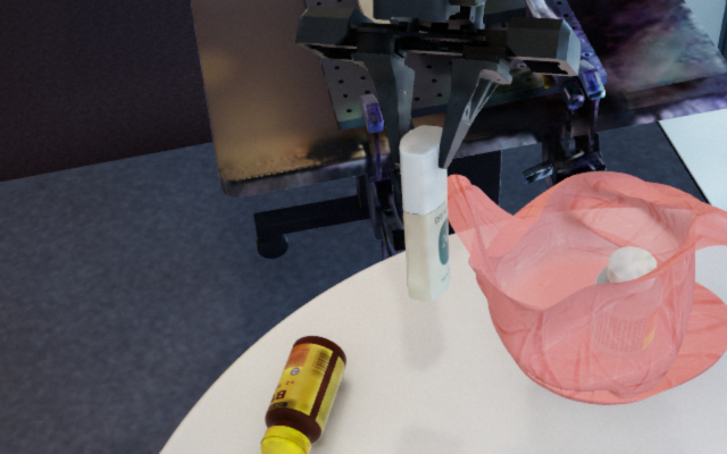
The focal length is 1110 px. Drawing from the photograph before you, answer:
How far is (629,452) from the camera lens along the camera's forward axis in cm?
90.6

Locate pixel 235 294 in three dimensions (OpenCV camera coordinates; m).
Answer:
(-0.286, 0.151, 2.475)

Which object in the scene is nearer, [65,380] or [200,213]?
[65,380]

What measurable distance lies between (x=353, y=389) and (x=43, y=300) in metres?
1.697

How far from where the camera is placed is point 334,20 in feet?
2.444

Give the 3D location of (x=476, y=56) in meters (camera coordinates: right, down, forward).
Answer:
(0.074, -0.112, 0.728)

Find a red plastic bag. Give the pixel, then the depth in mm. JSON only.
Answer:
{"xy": [671, 317], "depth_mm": 880}

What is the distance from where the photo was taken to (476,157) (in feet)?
4.344

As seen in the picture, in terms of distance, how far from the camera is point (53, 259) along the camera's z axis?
259.5 cm

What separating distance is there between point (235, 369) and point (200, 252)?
1.608 meters

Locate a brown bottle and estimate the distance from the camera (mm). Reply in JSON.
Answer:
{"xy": [293, 406], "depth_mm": 898}

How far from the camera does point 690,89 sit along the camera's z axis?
4.014ft

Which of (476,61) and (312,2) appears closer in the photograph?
(476,61)

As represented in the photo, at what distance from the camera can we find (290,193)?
269.4cm

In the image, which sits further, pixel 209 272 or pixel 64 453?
pixel 209 272

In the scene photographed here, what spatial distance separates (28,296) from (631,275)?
188.6 centimetres

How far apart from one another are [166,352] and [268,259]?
1.084 ft

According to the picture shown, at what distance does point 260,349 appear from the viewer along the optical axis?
100.6 cm

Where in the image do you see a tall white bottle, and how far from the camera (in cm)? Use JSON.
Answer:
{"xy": [425, 259], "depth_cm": 77.2}

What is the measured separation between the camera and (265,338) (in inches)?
39.91
